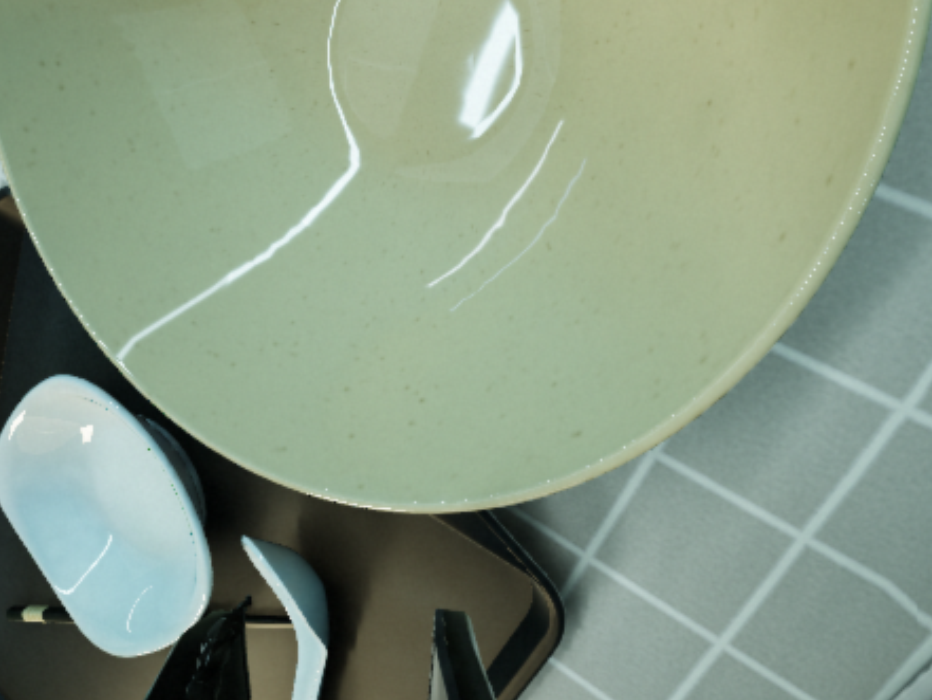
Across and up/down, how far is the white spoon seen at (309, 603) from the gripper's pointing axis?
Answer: Left by 2.2 cm and down by 11.4 cm
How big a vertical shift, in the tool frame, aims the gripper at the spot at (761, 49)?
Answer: Up by 8.7 cm
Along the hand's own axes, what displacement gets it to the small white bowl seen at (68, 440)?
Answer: Left by 15.0 cm, down by 10.7 cm and forward by 19.6 cm
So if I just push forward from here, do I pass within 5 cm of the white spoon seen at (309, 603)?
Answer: No
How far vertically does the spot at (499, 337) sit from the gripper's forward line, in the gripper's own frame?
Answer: Up by 1.2 cm
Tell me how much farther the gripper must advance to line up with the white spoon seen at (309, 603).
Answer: 10.9 cm
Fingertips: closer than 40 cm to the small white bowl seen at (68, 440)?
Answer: Yes
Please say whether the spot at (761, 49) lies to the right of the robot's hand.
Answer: Yes
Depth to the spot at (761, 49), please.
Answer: 12.8 cm
